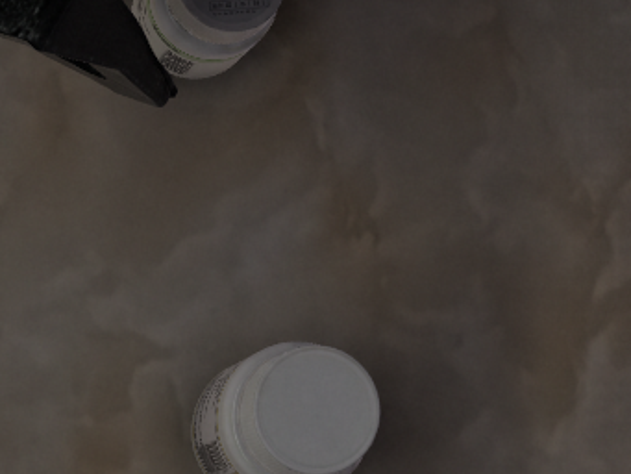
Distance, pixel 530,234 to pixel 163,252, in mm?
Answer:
88
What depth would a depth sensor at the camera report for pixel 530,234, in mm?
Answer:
872
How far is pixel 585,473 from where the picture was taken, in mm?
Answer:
867
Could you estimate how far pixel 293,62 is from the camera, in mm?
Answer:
865
